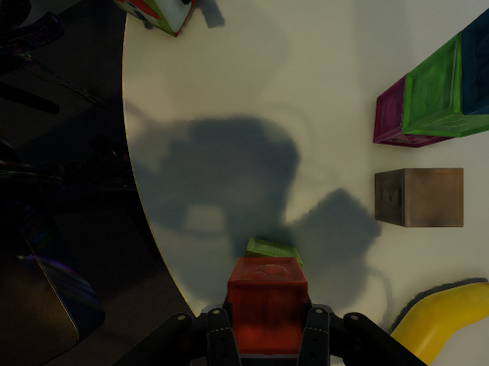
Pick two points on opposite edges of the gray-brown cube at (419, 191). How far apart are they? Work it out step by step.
Physical size ≈ 5.4 cm
Opposite edges: (419, 168), (419, 227)
Apparent size = 227 - 168 = 59 px
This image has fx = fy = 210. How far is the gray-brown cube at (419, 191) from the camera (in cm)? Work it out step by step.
Distance from the camera = focal length * physical size / apparent size = 210 * 5.4 / 59 = 19.2 cm
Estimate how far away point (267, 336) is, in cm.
13.6
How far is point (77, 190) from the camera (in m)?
0.284
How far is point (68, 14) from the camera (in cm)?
98.1
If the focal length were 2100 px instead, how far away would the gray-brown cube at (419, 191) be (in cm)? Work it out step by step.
Distance from the camera = focal length * physical size / apparent size = 2100 * 5.4 / 59 = 192.2 cm
